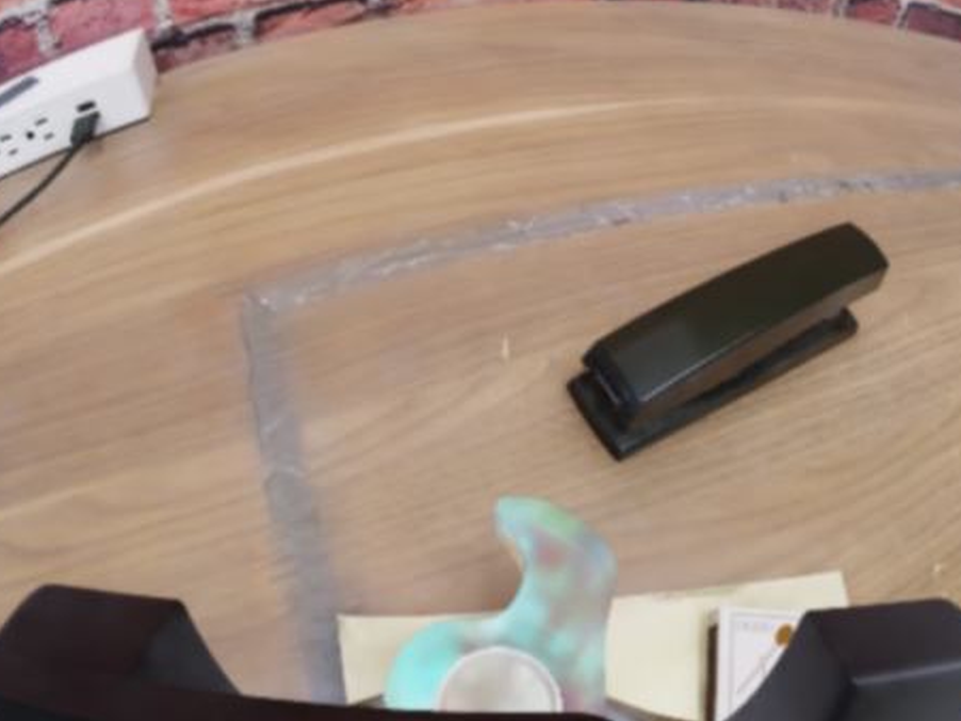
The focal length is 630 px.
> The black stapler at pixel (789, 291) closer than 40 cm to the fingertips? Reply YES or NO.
YES
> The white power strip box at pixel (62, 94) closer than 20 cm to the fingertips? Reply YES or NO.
NO
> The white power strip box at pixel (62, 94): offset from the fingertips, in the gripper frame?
27.9 cm left, 20.5 cm up, 25.0 cm forward
